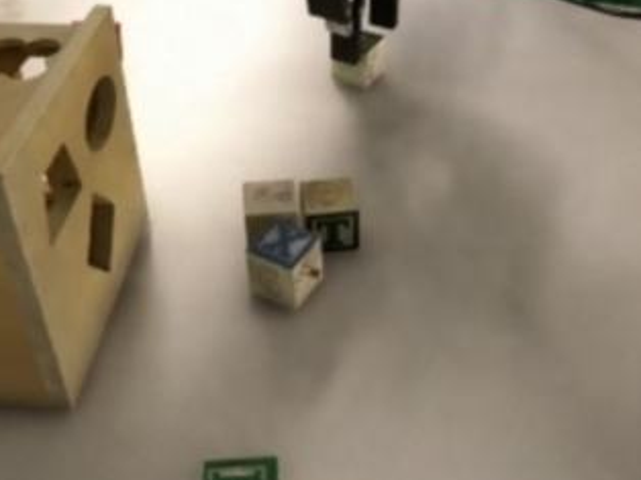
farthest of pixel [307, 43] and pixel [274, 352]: pixel [307, 43]
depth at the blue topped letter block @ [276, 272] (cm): 42.4
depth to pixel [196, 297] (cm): 44.5
